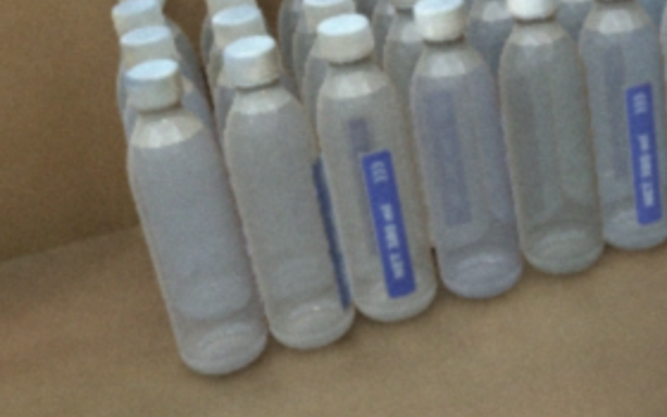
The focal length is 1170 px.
Prompt: Tell me: the water bottle at 620,134 or pixel 103,194, which is nearer the camera?
Response: the water bottle at 620,134

Prompt: Give me the range from the camera to pixel 134,44. Roughly is fine.
Response: ~0.74 metres

Prompt: What is the depth value of pixel 79,403? Roughly is fine.
Response: ~0.78 metres

Prompt: Is pixel 658,294 at less than 1 metre from the camera?
Response: yes

Prompt: For pixel 515,213 and pixel 8,77, whose distance to the camera is larger?
Response: pixel 8,77

Prompt: Estimate the camera's range to pixel 222,387. Roughly is fine.
Response: ~0.76 metres

